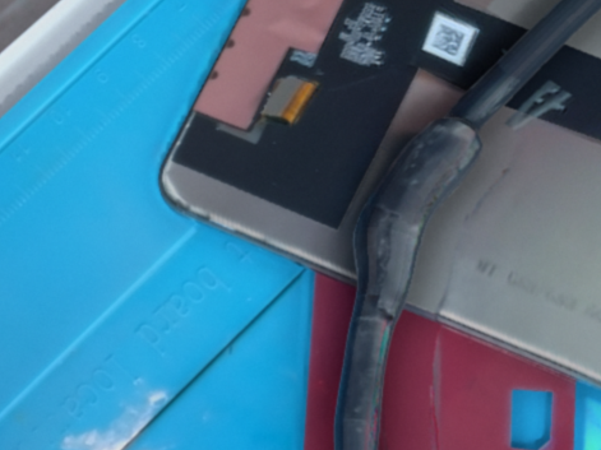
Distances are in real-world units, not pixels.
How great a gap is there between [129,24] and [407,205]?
67mm

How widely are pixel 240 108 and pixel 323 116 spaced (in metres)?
0.016

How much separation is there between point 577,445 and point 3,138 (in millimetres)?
120

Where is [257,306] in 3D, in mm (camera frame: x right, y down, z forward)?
(-8, 15, 531)

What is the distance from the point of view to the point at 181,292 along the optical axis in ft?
1.743

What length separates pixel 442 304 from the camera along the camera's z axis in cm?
52.5

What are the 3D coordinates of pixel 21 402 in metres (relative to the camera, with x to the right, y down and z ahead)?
(-0.051, 0.032, 0.524)

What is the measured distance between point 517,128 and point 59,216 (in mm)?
86

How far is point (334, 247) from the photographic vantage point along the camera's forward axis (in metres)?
0.529

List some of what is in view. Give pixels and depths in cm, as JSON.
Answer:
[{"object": "thick dark cable", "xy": [383, 246], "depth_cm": 51.8}]

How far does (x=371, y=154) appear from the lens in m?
0.536

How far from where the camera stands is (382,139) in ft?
1.760

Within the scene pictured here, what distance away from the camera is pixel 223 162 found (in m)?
0.535

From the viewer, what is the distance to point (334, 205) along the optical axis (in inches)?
20.95

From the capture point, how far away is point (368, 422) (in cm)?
50.8
